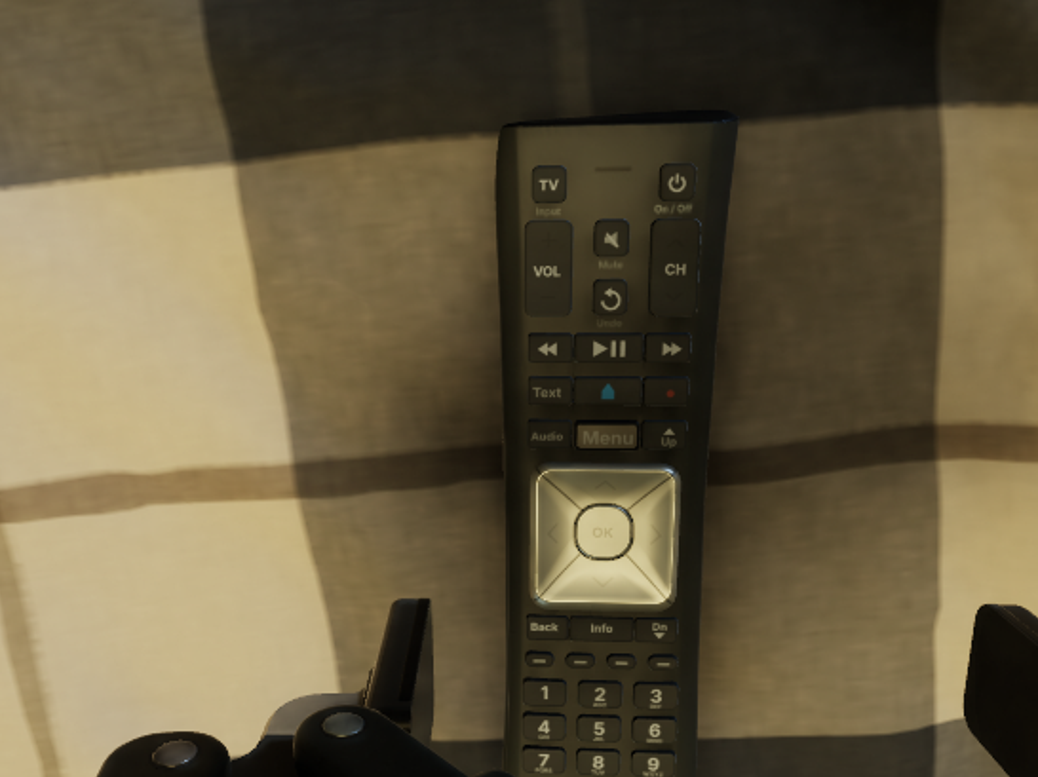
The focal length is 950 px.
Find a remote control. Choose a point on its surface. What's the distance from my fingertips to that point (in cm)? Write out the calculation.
Where the fingertips would meet: pixel (682, 617), depth ≈ 16.8 cm
Remote control: pixel (569, 261), depth ≈ 20.3 cm
Forward = object depth - fingertip depth = 20.3 - 16.8 = 3.5 cm
Right of the fingertips ≈ -1.5 cm
Down from the fingertips ≈ -6.9 cm
Straight-line distance = sqrt(forward^2 + right^2 + down^2) = sqrt(3.5^2 + (-1.5)^2 + (-6.9)^2) = 7.9 cm
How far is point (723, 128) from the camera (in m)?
0.198
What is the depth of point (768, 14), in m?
0.197
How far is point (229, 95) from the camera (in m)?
0.211
